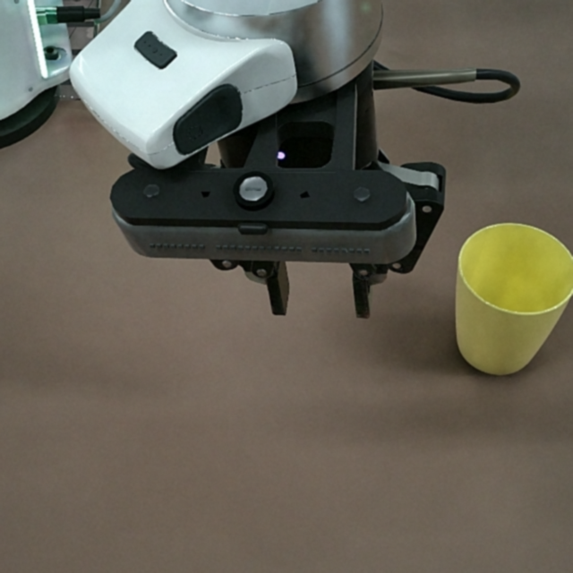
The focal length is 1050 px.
Prompt: Looking at this photo, what's the depth of the point at [485, 100]? Measure in cm.
Response: 51.6 cm

Prompt: What's the camera's distance to the yellow cup at [494, 309]? Measure in cm.
Response: 65.6 cm

Prompt: Measured from the camera, is the point at [28, 337] farther than the point at [500, 141]? Write 1 for yes and 0 for no.
Response: 0

Prompt: What is the distance between the point at [254, 405] and the yellow cup at [494, 309], measured point to point? Measure in cm.
Response: 17.5 cm

